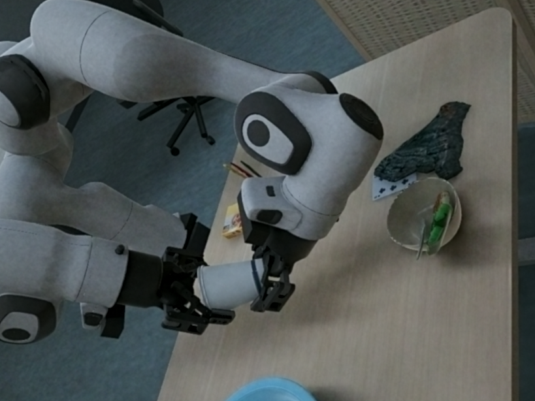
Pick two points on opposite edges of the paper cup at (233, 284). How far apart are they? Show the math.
Actual span ≈ 6.6 cm
Endpoints: (231, 262), (236, 307)
Apparent span = √((236 - 231)² + (307 - 262)²) = 45 px
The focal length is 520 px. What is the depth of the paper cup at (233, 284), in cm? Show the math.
Depth = focal length × actual span / apparent span = 520 × 6.6 / 45 = 76.3 cm
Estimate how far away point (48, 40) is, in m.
0.68
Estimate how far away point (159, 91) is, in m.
0.71
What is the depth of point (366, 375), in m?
0.75
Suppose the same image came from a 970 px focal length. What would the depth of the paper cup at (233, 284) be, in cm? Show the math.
Depth = focal length × actual span / apparent span = 970 × 6.6 / 45 = 142.3 cm
